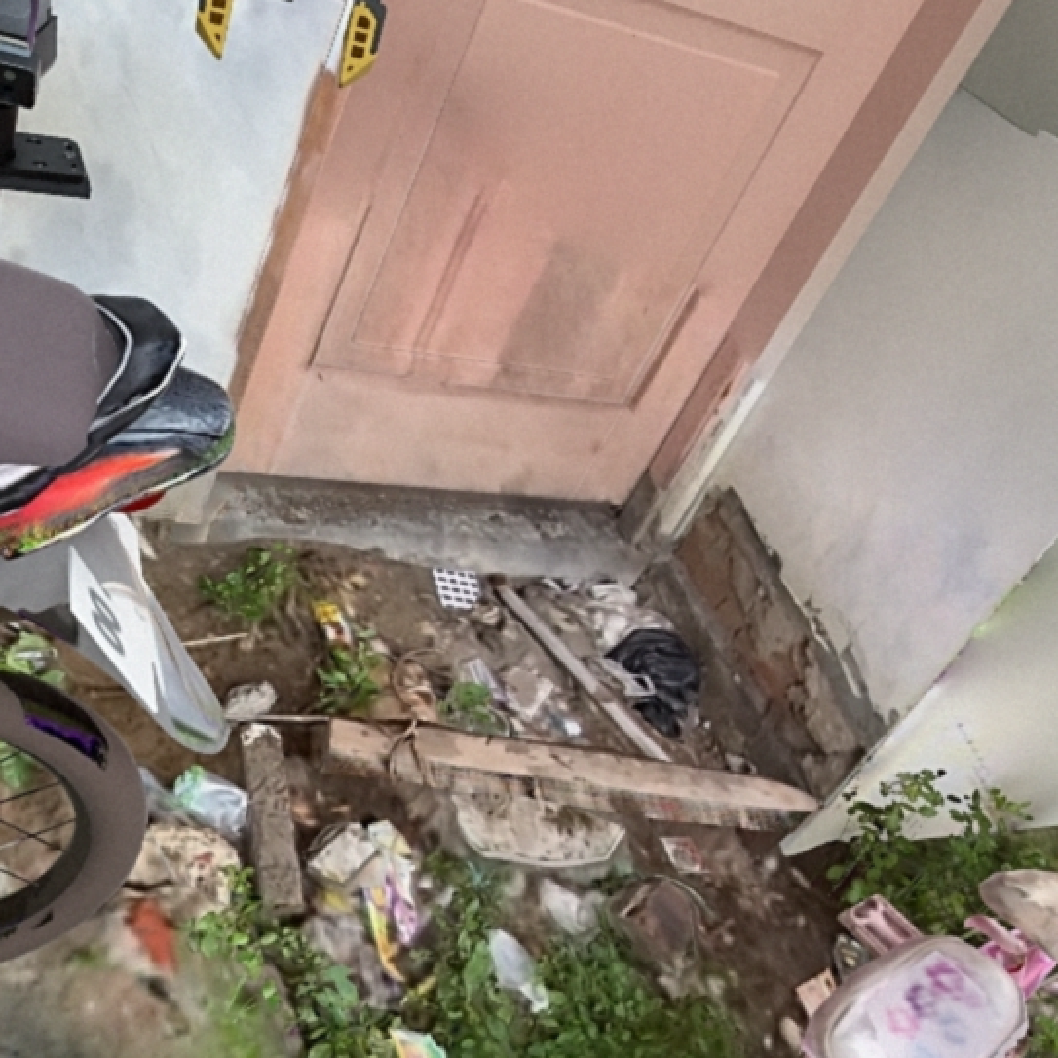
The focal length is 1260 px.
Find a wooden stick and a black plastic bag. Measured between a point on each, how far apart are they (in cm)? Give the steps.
Wooden stick: pixel (624, 723), depth ≈ 210.8 cm
Black plastic bag: pixel (671, 659), depth ≈ 229.8 cm
Offset in the image plane ≈ 14.4 cm
Depth offset = 229.8 − 210.8 = 19.0 cm
Distance = √(offset in the image plane² + depth offset²) = √(14.4² + 19.0²) = 23.8 cm
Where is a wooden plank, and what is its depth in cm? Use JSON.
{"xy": [423, 762], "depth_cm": 183.9}
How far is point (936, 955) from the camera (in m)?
1.399
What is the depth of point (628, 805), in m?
1.946
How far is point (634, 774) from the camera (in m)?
1.947
